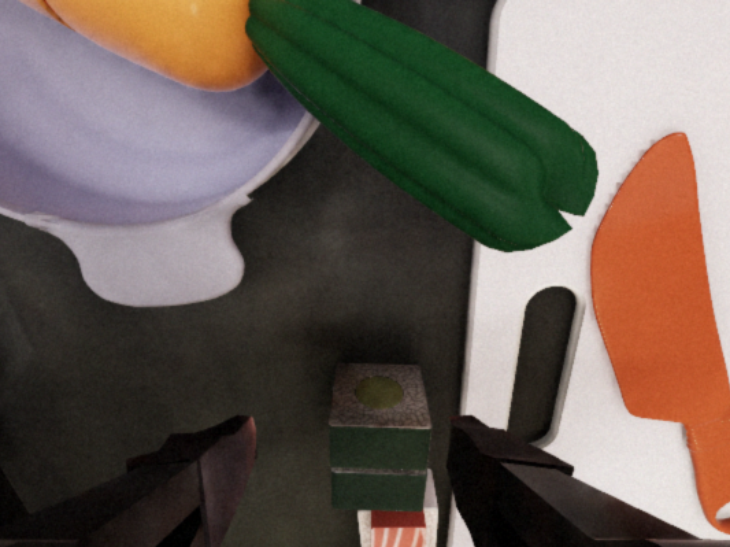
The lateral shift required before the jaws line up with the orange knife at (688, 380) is 13 cm to the right.
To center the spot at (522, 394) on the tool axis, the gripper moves 7 cm to the right and 1 cm down.
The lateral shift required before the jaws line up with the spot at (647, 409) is 12 cm to the right.
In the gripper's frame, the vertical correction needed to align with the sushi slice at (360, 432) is 1 cm down.
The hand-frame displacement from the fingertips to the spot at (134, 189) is 6 cm to the left, 7 cm up and 1 cm forward.
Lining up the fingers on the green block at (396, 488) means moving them 2 cm to the right and 4 cm down.
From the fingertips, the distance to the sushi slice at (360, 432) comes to 3 cm.
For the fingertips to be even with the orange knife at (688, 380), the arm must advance 5 cm.
